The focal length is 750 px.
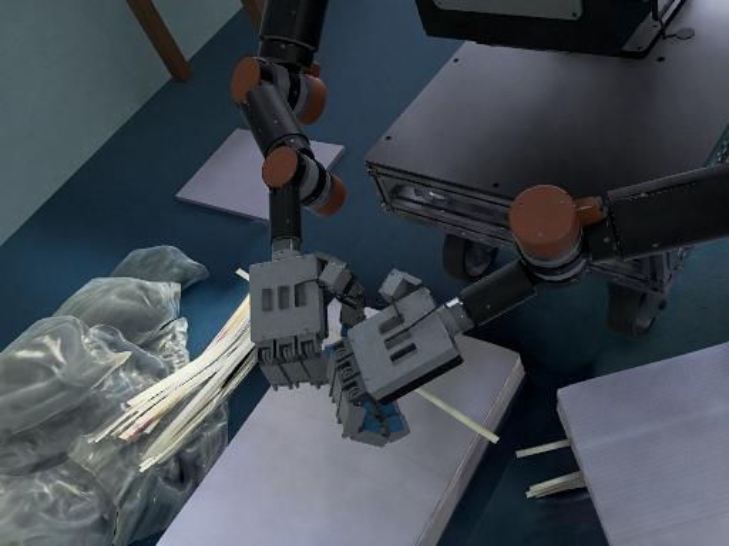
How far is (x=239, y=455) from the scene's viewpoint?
1.30 m

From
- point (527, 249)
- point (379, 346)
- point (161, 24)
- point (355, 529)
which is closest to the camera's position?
point (527, 249)

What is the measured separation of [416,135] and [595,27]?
389 mm

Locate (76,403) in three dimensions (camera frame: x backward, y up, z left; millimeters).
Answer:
(-1440, -252, 557)

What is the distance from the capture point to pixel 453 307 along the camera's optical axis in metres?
0.87

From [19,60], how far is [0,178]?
0.33 m

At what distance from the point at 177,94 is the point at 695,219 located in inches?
77.94

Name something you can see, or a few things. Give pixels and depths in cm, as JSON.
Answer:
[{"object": "long thin strip", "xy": [425, 391], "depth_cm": 101.5}]

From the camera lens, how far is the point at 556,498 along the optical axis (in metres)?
1.16

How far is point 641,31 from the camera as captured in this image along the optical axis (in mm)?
1221

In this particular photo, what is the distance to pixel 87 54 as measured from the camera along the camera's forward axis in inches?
88.22

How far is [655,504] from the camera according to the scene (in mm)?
1010

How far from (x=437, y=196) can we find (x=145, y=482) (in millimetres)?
723

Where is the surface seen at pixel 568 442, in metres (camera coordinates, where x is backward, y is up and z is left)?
(-1.122, -0.256, -0.308)

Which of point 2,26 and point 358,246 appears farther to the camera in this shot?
point 2,26

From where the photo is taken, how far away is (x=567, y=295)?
139.7 cm

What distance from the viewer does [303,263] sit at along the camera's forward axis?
3.371 feet

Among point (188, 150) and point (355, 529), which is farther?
point (188, 150)
